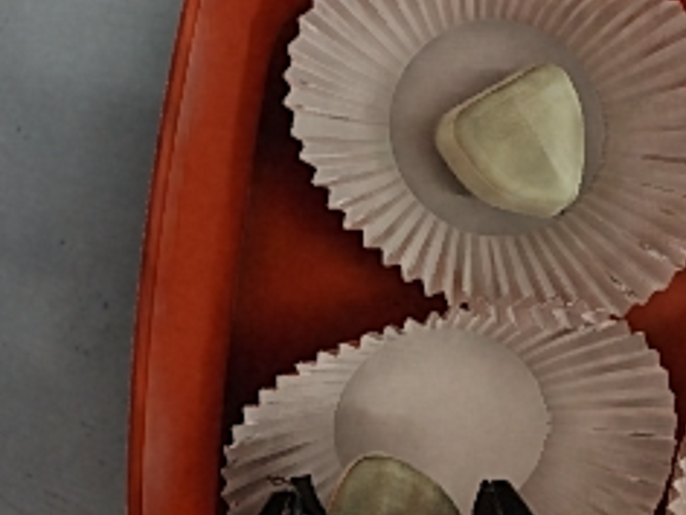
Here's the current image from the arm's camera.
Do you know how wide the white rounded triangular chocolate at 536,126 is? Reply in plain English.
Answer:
The real-world width of the white rounded triangular chocolate at 536,126 is close to 2.7 cm.
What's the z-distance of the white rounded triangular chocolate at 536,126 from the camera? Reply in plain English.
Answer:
Looking through the camera, the white rounded triangular chocolate at 536,126 is about 10.8 cm away.
